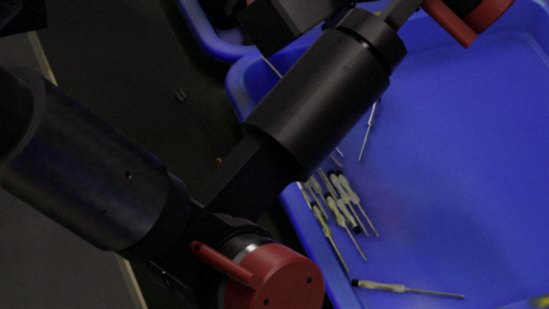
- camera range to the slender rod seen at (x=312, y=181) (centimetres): 151
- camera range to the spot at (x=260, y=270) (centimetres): 111
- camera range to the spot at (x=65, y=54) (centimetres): 169
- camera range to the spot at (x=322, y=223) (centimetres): 147
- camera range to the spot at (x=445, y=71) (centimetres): 162
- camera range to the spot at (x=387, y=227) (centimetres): 147
